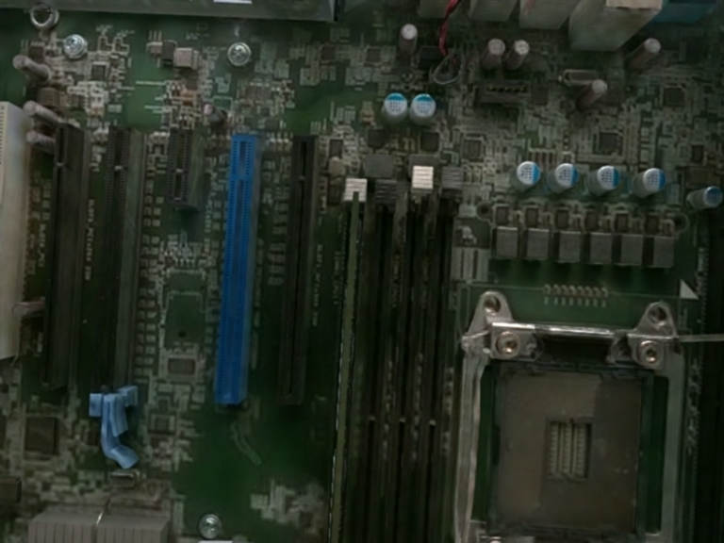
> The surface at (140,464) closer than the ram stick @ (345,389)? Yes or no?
no
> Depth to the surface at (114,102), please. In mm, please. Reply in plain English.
Seen from the camera, the surface at (114,102) lies at a depth of 188 millimeters.
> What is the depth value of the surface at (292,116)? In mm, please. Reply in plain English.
From the viewpoint of this photo, the surface at (292,116) is 186 millimeters away.
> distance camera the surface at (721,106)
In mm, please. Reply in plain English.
The z-distance from the camera to the surface at (721,106) is 183 millimeters.
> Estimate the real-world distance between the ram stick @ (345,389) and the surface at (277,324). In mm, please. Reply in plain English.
The distance separating the ram stick @ (345,389) and the surface at (277,324) is roughly 44 millimeters.
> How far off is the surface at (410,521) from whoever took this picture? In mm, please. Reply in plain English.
Measured from the camera, the surface at (410,521) is 184 millimeters away.
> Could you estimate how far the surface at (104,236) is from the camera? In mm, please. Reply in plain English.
The distance from the camera to the surface at (104,236) is 177 millimeters.
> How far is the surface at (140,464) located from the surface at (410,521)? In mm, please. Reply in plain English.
Straight-line distance, the surface at (140,464) to the surface at (410,521): 96 millimeters.
